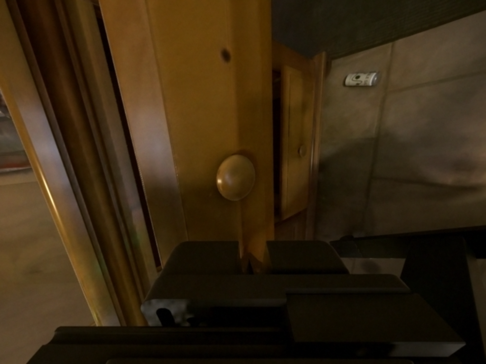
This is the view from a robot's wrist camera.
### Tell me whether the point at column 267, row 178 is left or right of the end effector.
right

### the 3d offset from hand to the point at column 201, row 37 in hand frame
left 39 millimetres, up 185 millimetres and forward 58 millimetres

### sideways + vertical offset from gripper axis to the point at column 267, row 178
right 29 millimetres and up 48 millimetres

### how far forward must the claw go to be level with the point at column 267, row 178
roughly 82 millimetres

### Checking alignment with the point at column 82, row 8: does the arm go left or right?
left

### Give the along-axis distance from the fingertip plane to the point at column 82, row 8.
roughly 218 millimetres

